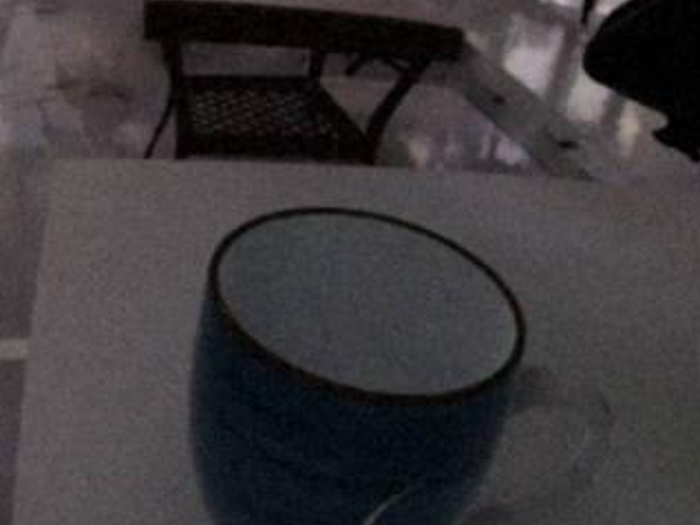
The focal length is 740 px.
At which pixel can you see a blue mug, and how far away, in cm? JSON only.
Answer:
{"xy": [327, 325], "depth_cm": 22.4}

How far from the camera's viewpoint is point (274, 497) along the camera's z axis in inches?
6.23

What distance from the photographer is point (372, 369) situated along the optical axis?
0.754 ft

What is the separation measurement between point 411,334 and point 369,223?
0.122 feet

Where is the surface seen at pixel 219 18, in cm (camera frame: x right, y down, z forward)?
(-23.0, -43.9, 125.7)

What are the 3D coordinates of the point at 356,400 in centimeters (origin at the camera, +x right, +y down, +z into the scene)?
(0.1, 2.7, 14.1)

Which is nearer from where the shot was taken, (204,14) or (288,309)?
(288,309)

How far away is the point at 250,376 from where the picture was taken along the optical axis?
5.87 inches

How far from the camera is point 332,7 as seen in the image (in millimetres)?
1336

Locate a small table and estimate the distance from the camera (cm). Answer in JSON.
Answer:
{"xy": [389, 12], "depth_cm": 138.2}

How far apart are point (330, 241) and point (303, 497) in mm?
78

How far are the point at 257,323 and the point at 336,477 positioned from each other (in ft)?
0.232

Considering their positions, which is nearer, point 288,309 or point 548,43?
point 288,309

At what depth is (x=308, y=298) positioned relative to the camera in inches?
8.54

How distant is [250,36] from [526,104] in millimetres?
510

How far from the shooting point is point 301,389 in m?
0.143

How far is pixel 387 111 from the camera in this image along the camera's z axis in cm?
153.6

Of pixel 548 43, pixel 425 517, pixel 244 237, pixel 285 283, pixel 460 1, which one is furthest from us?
pixel 460 1

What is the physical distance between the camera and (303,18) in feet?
4.229
